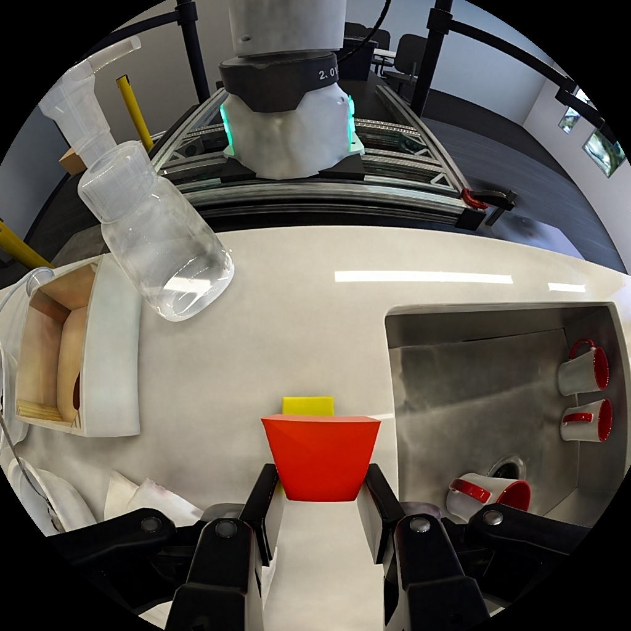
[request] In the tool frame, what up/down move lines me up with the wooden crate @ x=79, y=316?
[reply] 3.0 inches up
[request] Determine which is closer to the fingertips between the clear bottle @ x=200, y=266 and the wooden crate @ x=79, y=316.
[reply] clear bottle
